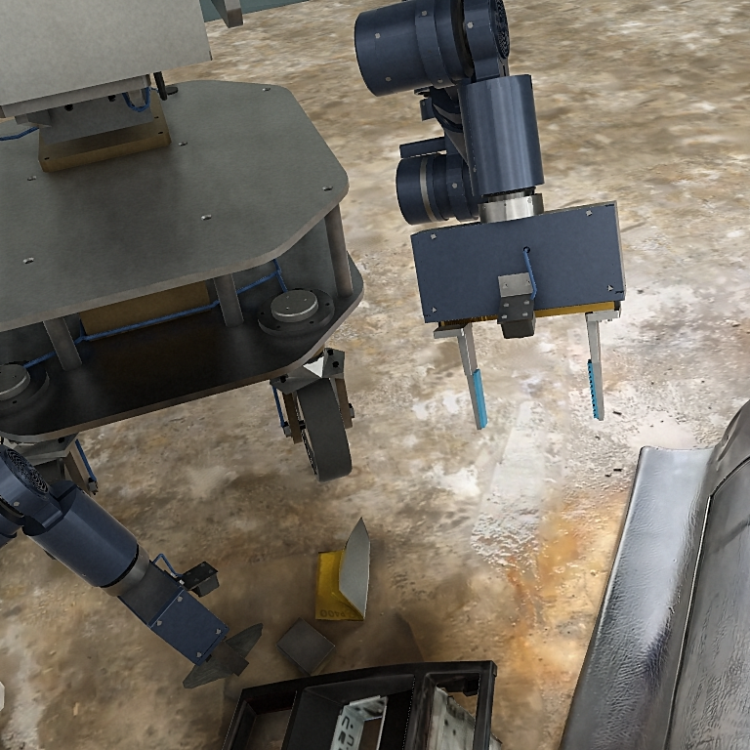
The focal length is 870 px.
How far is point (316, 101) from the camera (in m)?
2.35
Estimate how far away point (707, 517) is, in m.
1.00
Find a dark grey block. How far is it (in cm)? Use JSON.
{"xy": [309, 648], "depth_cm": 97.5}
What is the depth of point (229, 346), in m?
1.01
